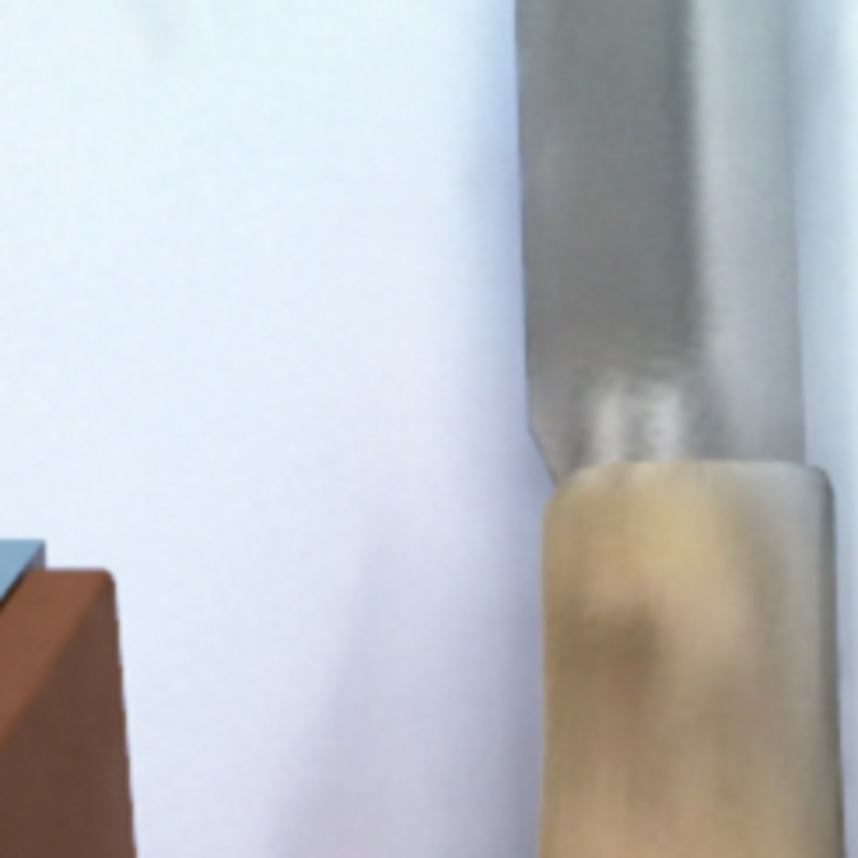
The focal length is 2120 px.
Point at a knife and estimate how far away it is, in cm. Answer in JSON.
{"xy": [667, 225], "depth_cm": 17.7}
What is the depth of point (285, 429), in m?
0.179
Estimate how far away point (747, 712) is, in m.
0.154
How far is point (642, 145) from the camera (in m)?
0.180
